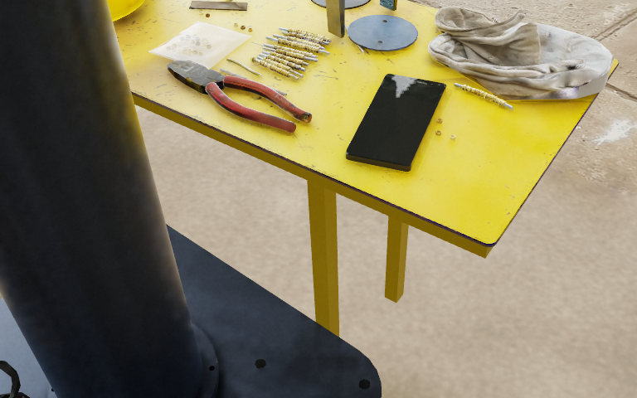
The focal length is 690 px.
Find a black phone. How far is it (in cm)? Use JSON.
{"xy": [400, 138], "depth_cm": 69.8}
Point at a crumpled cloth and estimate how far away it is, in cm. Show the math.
Pixel: (484, 46)
Edge pixels: (434, 22), (601, 91)
Apparent size = √((601 − 434)² + (91 − 22)²) = 181 px
Actual size ≈ 21.8 cm
Depth = focal length × actual size ÷ apparent size = 690 × 21.8 ÷ 181 = 83.1 cm
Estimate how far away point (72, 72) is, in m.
0.457
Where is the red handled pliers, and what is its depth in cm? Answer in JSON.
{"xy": [192, 75], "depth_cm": 79.1}
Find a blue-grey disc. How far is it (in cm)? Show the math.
Pixel: (371, 31)
Edge pixels: (347, 33), (417, 33)
Apparent size = 417 − 347 = 70 px
Actual size ≈ 8.7 cm
Depth = focal length × actual size ÷ apparent size = 690 × 8.7 ÷ 70 = 85.8 cm
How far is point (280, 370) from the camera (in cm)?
80.4
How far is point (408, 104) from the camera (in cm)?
74.1
